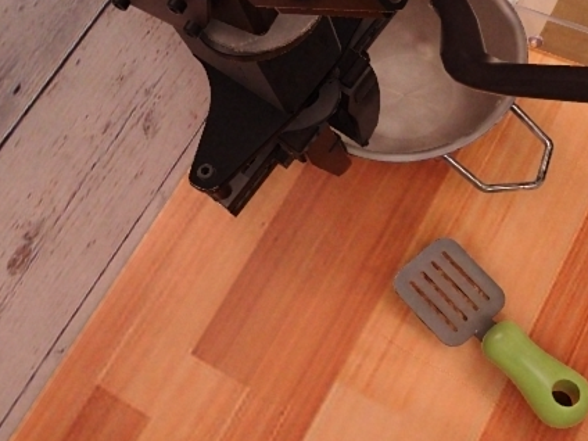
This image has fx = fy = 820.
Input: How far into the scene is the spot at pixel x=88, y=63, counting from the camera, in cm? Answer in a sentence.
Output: It's 28.2cm away.
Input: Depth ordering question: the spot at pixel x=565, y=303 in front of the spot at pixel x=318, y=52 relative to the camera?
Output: nope
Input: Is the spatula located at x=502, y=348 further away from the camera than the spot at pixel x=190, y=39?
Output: yep
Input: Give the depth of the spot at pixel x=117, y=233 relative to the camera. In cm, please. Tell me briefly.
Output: Close to 35.1cm.
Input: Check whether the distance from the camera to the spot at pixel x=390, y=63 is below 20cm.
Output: nope
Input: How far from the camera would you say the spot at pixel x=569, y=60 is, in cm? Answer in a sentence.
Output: I'd estimate 38.0cm.
